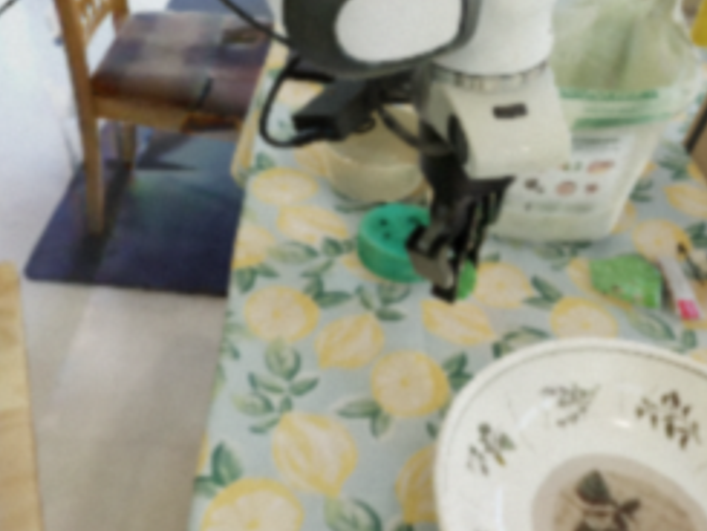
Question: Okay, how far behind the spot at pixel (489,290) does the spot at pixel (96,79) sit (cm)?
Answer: 85.6 cm

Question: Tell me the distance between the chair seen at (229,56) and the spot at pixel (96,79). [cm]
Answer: 29.0 cm

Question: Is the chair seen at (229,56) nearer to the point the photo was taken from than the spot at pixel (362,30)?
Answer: nope

